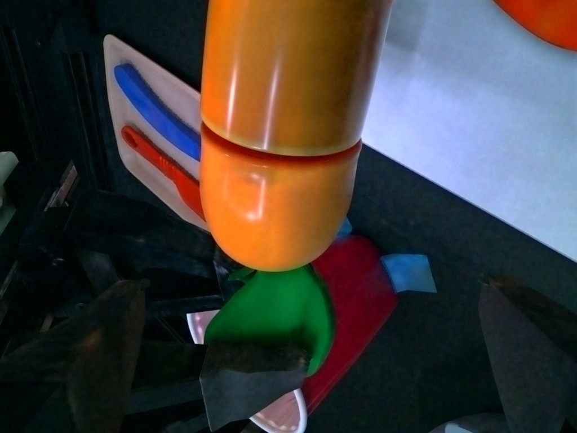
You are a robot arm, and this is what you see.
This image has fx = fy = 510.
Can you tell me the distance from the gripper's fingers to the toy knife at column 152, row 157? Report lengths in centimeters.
41.7 cm
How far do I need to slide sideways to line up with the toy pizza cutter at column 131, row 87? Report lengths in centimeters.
left: 14.2 cm
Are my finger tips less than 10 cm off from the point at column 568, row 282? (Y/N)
N
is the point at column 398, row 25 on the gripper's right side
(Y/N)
Y
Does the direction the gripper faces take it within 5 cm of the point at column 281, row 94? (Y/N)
Y
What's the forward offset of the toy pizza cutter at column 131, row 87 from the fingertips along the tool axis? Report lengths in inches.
13.8 in
